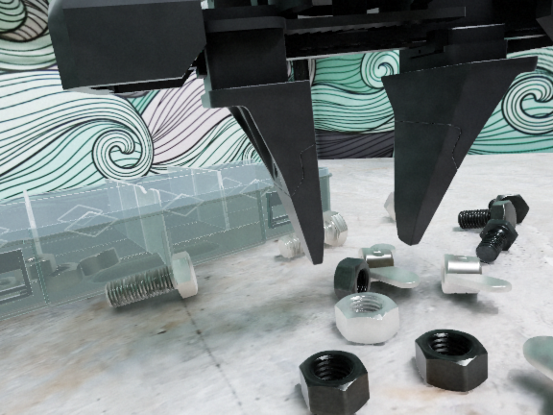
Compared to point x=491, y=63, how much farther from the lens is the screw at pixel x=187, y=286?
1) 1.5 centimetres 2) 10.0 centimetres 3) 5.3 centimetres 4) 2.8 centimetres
2

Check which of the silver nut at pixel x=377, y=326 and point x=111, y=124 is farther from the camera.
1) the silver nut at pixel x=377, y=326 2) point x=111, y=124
2

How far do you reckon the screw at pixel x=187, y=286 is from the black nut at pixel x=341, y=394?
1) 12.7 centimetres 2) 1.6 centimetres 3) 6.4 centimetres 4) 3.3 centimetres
1

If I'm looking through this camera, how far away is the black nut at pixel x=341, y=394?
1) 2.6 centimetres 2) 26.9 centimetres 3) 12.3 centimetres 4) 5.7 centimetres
3

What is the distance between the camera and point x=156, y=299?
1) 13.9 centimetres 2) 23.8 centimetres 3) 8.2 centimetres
2

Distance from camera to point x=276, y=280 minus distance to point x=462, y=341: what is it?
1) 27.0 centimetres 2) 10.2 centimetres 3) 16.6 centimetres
2

